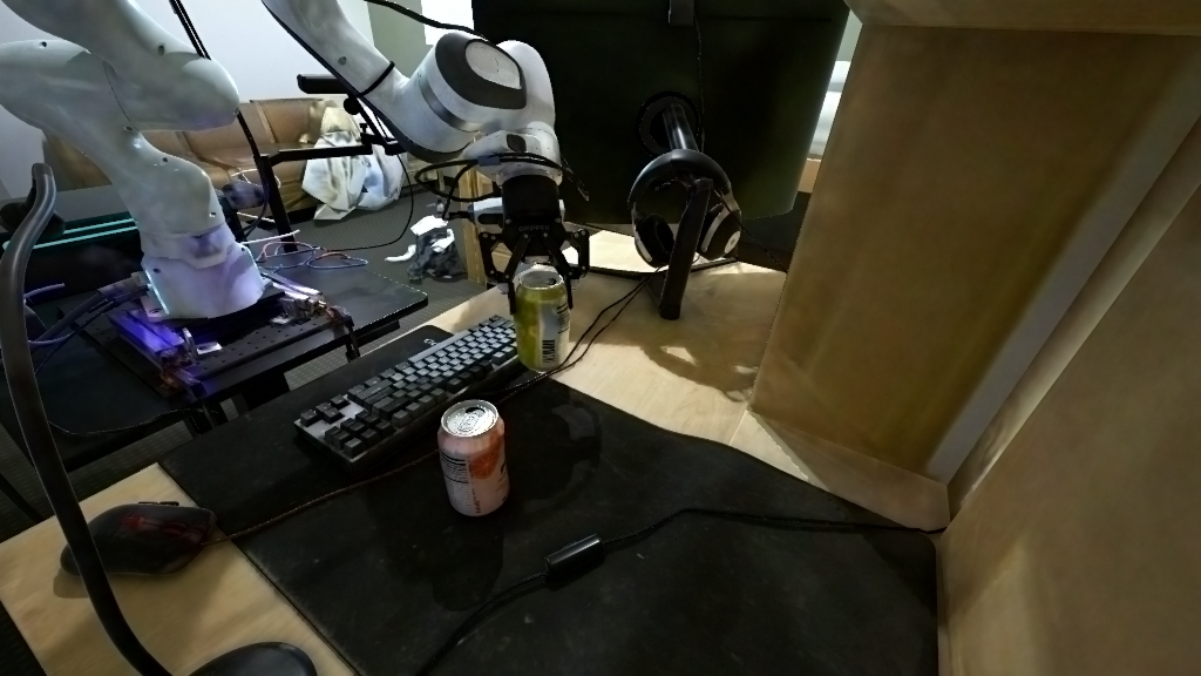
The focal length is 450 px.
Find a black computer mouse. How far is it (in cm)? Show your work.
Pixel: (169, 533)
Endpoints: (151, 502), (151, 574)
Apparent size = 574 − 502 = 72 px
Actual size ≈ 7.1 cm
Depth = focal length × actual size / apparent size = 450 × 7.1 / 72 = 44.4 cm
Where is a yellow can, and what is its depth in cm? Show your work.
Pixel: (531, 316)
Endpoints: (541, 271), (541, 372)
Apparent size = 372 − 271 = 101 px
Actual size ≈ 13.0 cm
Depth = focal length × actual size / apparent size = 450 × 13.0 / 101 = 57.9 cm
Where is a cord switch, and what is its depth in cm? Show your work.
Pixel: (574, 559)
Endpoints: (546, 569), (602, 541)
Apparent size = √((602 − 546)² + (569 − 541)²) = 63 px
Actual size ≈ 5.9 cm
Depth = focal length × actual size / apparent size = 450 × 5.9 / 63 = 42.1 cm
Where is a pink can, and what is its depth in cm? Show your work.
Pixel: (475, 447)
Endpoints: (467, 400), (478, 516)
Apparent size = √((478 − 467)² + (516 − 400)²) = 117 px
Actual size ≈ 12.3 cm
Depth = focal length × actual size / apparent size = 450 × 12.3 / 117 = 47.3 cm
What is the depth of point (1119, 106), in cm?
35.3
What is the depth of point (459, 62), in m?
0.50
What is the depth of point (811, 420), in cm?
60.2
